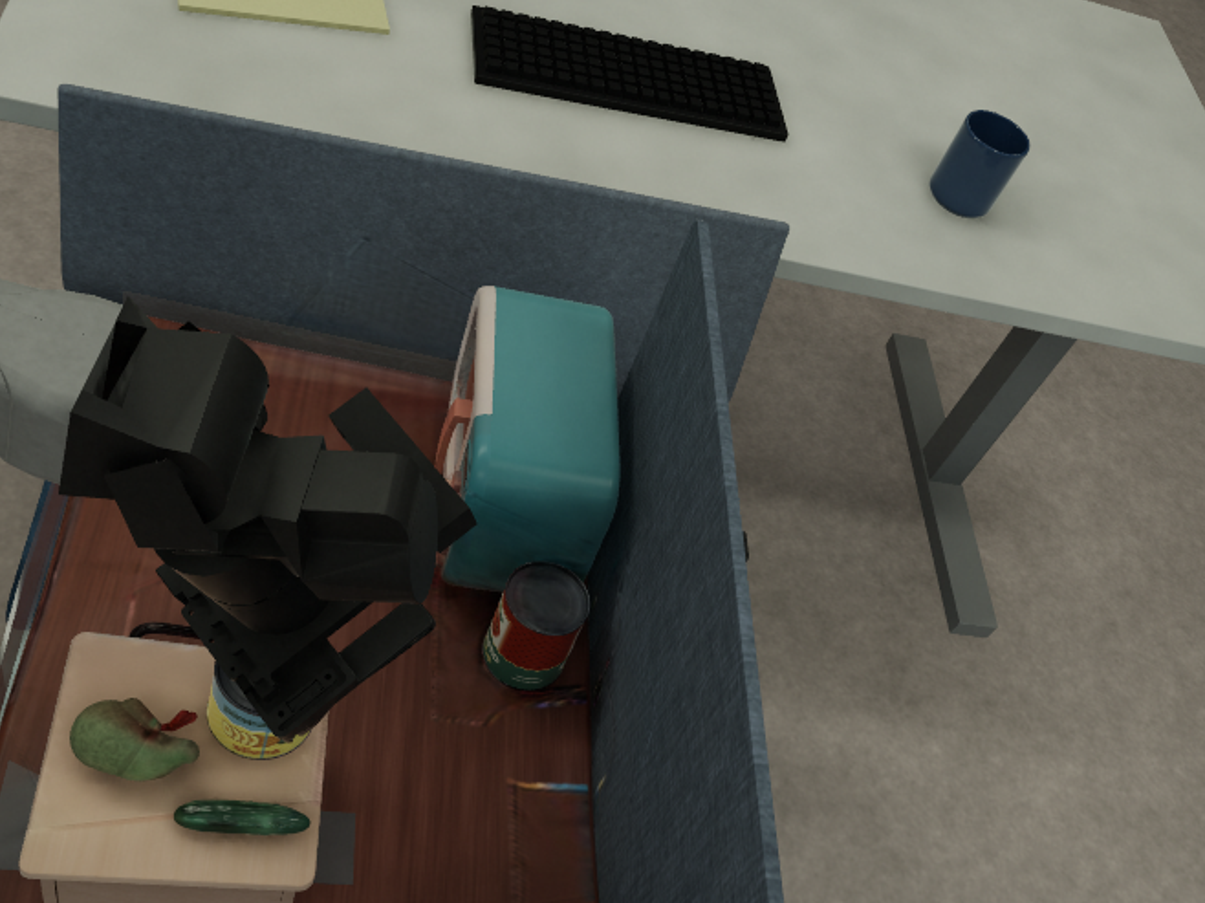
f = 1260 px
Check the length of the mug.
Roughly 12.1 cm at its longest.
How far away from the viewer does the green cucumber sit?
About 71.3 cm.
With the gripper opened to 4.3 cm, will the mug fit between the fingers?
No
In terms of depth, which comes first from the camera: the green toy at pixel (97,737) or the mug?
I'd say the green toy.
